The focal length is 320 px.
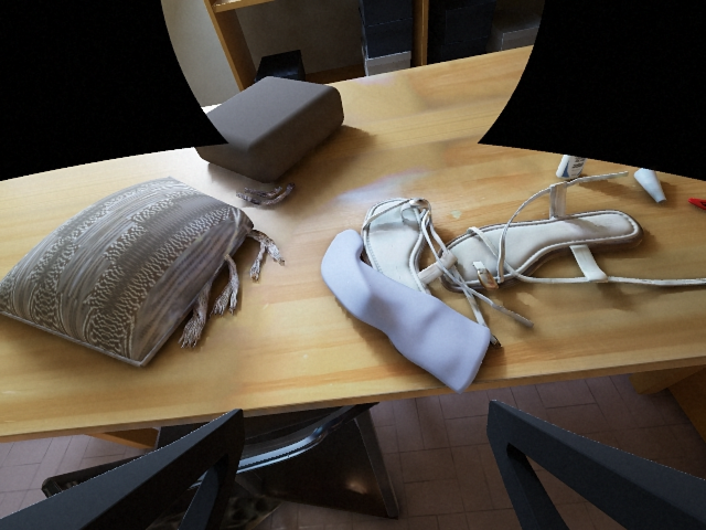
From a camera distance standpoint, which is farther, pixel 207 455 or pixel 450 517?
pixel 450 517

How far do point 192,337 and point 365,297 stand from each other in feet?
0.75

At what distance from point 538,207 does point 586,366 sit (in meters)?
0.23

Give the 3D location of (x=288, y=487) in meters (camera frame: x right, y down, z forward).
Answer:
(-0.193, 0.666, 0.950)

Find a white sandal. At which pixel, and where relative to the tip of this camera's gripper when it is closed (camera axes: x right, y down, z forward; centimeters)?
(394, 242), offset (5.3, -8.8, 32.3)

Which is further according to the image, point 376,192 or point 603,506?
point 376,192

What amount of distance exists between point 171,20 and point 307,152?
1.46 m

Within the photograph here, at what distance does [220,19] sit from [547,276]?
150.9 cm

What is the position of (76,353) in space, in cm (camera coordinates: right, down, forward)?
(-36.2, 11.6, 41.5)

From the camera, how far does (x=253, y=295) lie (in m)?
0.43

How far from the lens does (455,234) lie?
447 mm

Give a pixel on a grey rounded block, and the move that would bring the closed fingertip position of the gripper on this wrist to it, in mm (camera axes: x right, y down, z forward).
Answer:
(263, 114), offset (-171, -335, 470)

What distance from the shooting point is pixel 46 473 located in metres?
1.08

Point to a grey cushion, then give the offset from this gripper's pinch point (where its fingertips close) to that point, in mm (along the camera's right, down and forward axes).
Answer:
[124,262], offset (-295, -60, 286)

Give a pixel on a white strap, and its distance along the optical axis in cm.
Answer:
(667, 283), 35.1 cm

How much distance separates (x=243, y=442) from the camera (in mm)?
115

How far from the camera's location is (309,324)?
1.285ft

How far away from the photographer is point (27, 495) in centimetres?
104.8

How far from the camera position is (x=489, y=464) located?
917 millimetres

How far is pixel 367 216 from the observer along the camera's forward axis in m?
0.49

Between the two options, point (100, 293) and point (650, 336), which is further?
point (100, 293)
